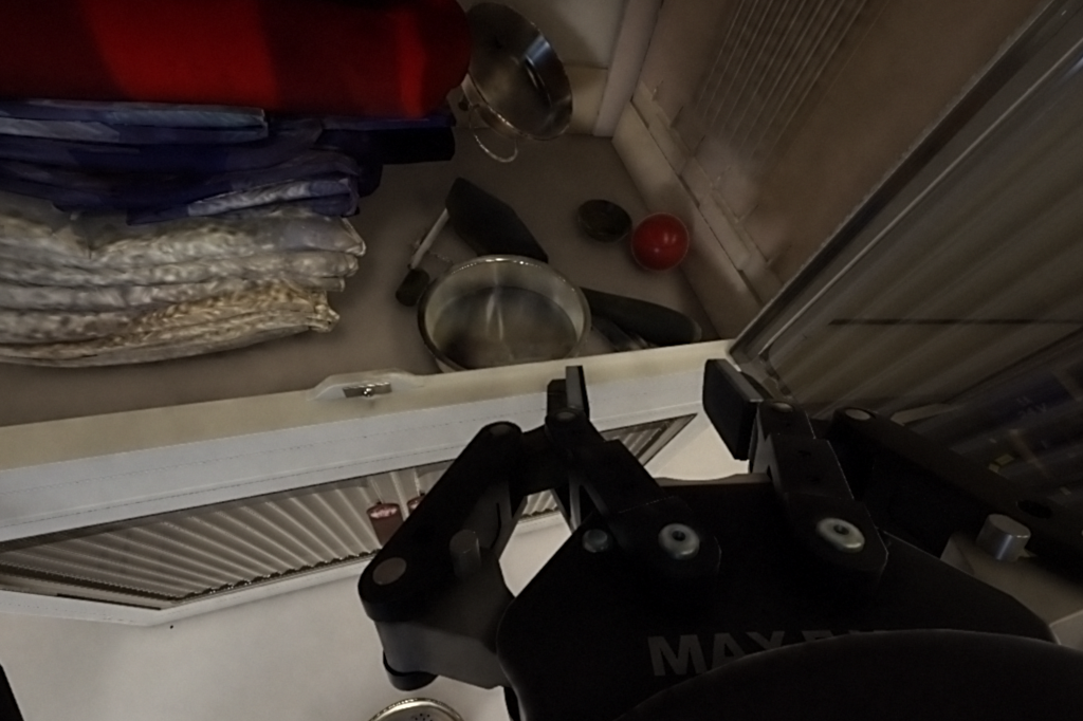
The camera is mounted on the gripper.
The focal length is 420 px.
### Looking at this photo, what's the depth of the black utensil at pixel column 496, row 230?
around 27.2 cm

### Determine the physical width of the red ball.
around 3.8 cm

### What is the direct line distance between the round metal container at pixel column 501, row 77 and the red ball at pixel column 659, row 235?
around 15.0 cm

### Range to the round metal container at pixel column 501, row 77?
around 28.5 cm

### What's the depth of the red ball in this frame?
around 28.2 cm

